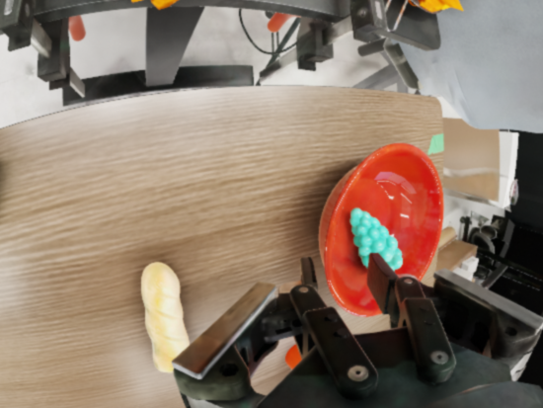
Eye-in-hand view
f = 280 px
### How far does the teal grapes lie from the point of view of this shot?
0.251 m

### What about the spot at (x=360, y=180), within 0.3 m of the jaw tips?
yes

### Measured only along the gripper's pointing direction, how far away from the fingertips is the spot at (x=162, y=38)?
0.274 m

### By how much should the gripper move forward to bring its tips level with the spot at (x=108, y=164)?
0.010 m

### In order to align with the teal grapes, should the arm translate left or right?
right

